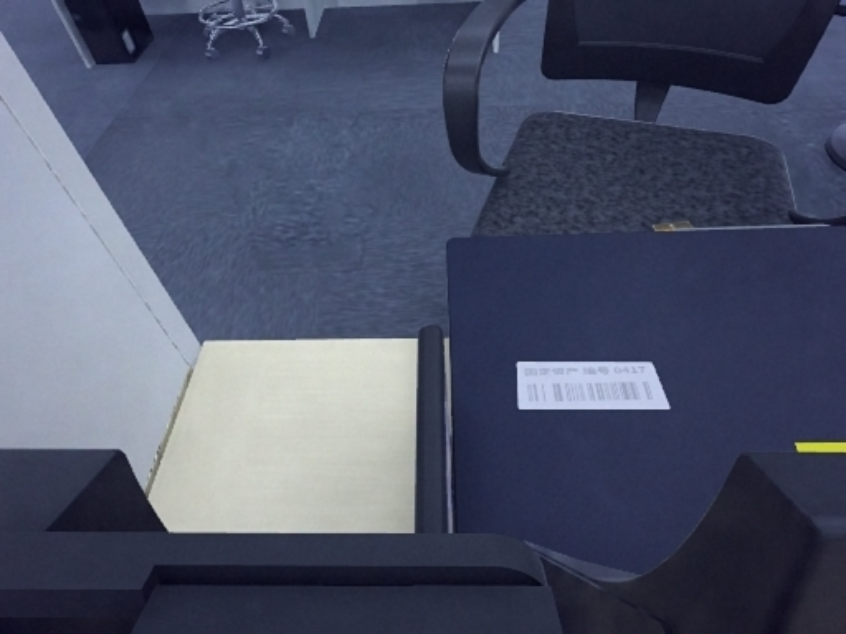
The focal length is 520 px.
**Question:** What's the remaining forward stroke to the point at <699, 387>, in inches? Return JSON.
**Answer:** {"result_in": 4}

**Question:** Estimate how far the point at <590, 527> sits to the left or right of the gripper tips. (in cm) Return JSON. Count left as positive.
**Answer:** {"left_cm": -6}

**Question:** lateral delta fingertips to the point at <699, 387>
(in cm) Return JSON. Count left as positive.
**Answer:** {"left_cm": -12}

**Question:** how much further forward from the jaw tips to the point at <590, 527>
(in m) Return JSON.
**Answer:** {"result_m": 0.04}

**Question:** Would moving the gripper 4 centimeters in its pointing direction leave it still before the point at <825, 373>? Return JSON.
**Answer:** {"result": true}

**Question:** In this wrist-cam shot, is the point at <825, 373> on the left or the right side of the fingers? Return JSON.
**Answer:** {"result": "right"}

